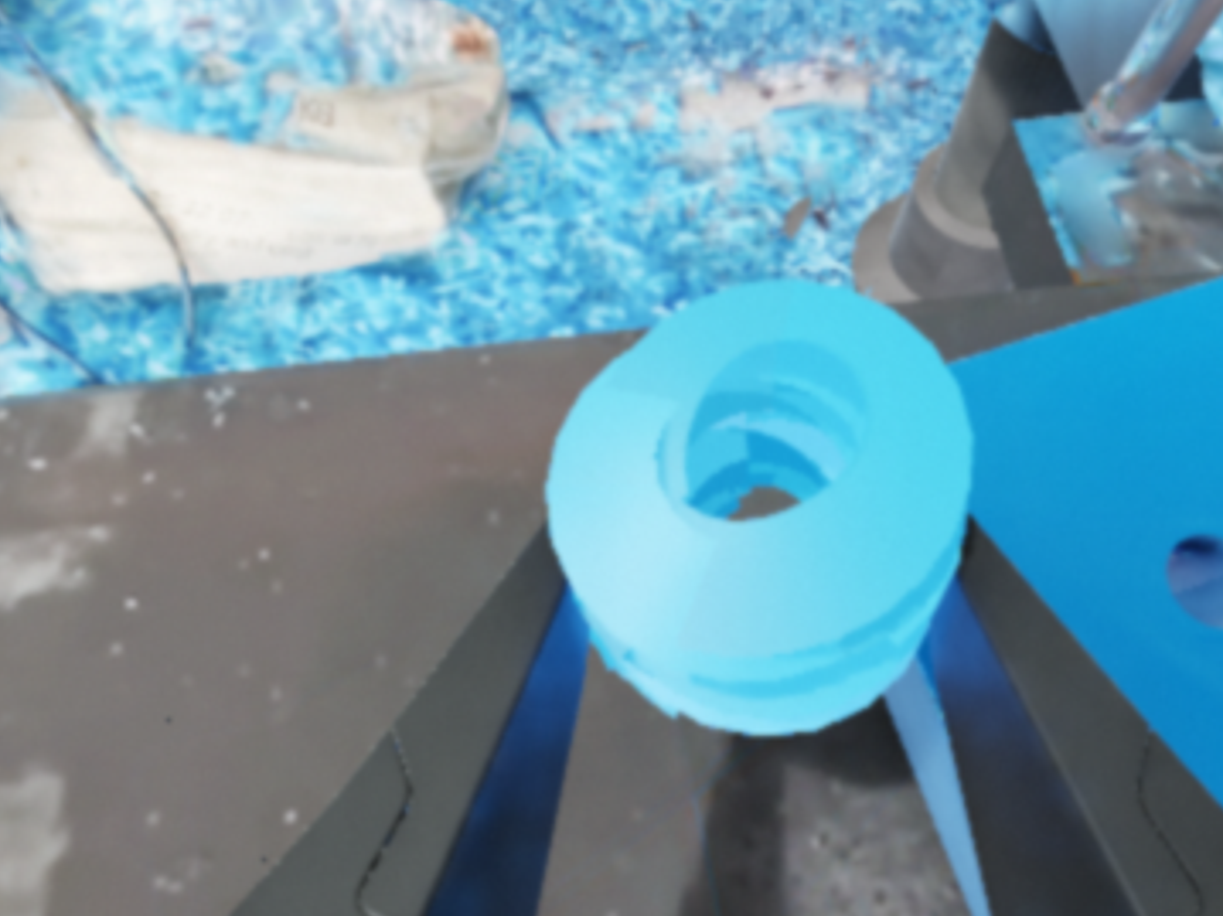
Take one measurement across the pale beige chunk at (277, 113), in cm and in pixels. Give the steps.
Real span ≈ 36.5 cm
Opposite edges: (98, 139), (507, 81)
Apparent span = √((507 − 98)² + (139 − 81)²) = 413 px
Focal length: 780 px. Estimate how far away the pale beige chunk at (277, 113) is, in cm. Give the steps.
Distance = focal length × real span / apparent span = 780 × 36.5 / 413 = 68.9 cm
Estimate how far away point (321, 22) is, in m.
0.70
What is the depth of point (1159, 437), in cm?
16.8
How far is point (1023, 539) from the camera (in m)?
0.16
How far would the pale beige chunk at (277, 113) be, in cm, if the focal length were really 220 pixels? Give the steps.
Distance = focal length × real span / apparent span = 220 × 36.5 / 413 = 19.4 cm
